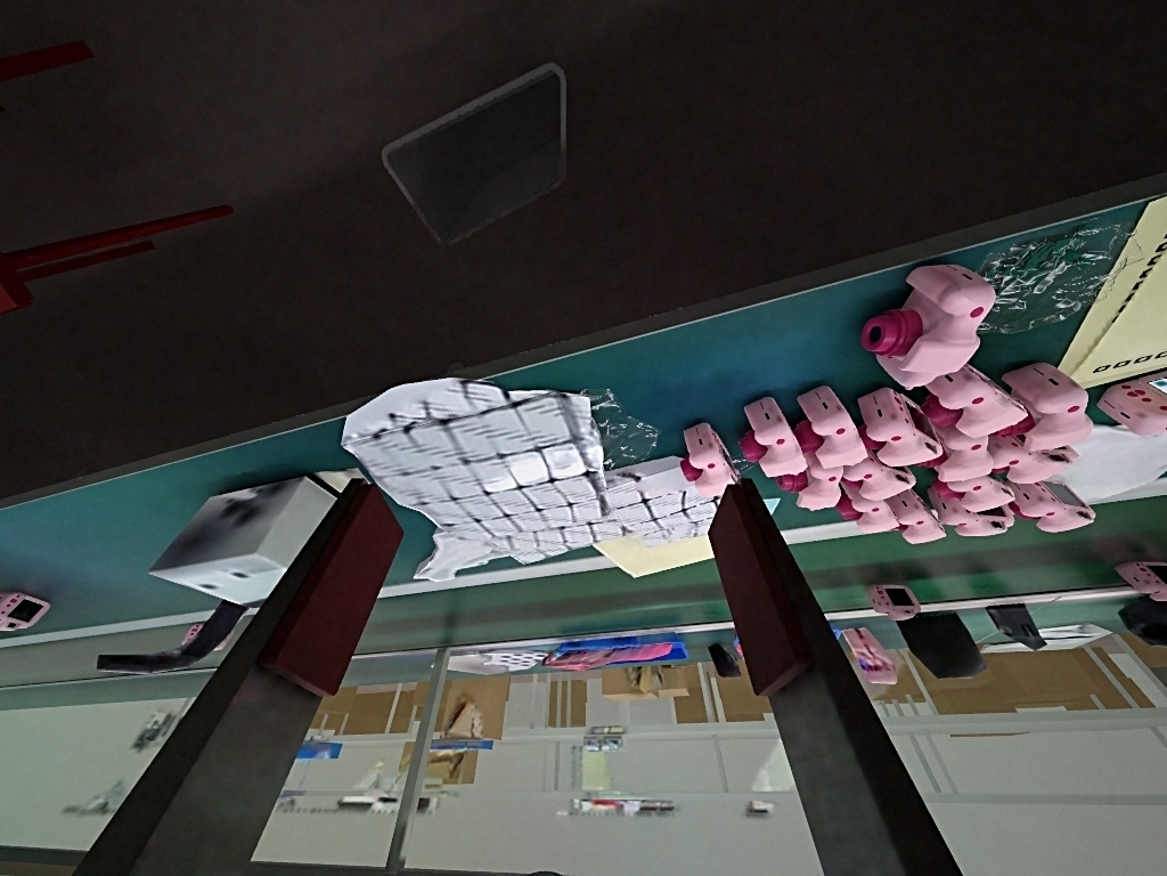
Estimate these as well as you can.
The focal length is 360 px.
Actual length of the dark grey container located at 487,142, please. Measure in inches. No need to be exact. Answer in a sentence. It measures roughly 11 inches.
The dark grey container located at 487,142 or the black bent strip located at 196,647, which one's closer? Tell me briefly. Looks like the black bent strip.
